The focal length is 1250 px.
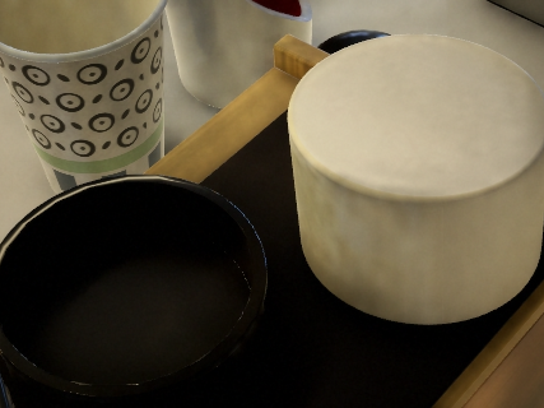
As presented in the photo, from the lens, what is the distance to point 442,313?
1.017ft

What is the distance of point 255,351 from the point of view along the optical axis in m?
0.314

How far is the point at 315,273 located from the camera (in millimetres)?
325

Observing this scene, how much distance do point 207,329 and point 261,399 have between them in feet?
0.081

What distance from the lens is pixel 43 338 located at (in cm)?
31.9

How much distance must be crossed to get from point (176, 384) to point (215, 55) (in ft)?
1.162

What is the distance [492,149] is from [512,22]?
1.358 feet

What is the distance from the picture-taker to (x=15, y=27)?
0.587 metres

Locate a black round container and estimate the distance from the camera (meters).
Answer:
(168, 283), 0.329 meters

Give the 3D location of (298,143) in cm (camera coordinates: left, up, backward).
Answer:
(-0.6, 1.5, -30.0)

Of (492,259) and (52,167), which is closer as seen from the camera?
(492,259)

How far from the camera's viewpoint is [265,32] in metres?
0.613

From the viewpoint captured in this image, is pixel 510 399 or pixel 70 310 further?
pixel 510 399

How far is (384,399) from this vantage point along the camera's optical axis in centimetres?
30.4

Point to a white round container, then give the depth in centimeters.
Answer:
(470, 138), 29.8 centimeters

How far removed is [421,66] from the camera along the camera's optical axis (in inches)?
12.50

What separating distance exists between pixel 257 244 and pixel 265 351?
0.027 m

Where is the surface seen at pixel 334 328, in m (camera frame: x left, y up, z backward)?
(-0.016, -0.032, -0.319)

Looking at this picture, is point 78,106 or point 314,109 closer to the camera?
point 314,109
